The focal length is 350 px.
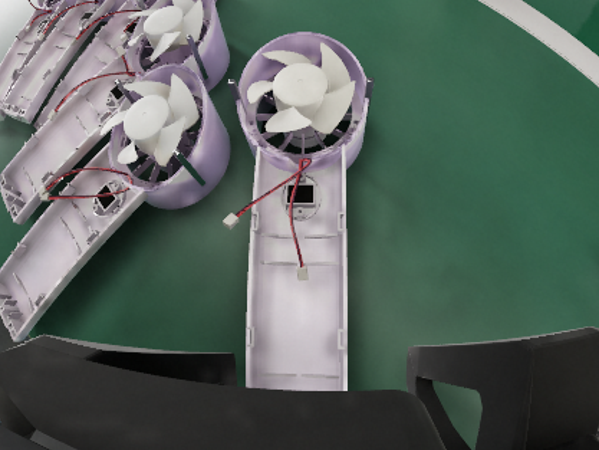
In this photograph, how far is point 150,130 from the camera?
0.485ft

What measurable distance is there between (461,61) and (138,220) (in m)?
0.23

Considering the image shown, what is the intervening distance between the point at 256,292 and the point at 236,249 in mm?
35

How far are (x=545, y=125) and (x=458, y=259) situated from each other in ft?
0.37

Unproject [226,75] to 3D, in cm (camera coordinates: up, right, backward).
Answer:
(9.4, -4.8, -20.7)

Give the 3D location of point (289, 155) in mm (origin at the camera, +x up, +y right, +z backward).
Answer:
(33, -5, -165)

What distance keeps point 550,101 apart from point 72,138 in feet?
1.03

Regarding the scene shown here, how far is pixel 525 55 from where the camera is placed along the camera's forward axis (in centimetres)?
19.7

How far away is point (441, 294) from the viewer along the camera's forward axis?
163 mm

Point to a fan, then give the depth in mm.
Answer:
(150, 127), 148 mm

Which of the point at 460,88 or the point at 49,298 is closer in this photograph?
the point at 49,298

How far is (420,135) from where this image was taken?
0.19 meters

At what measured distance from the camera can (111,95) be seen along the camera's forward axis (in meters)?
0.19

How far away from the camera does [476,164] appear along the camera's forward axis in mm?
178

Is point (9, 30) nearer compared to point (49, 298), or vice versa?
point (49, 298)

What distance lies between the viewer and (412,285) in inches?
6.51

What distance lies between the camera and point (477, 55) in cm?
19.8
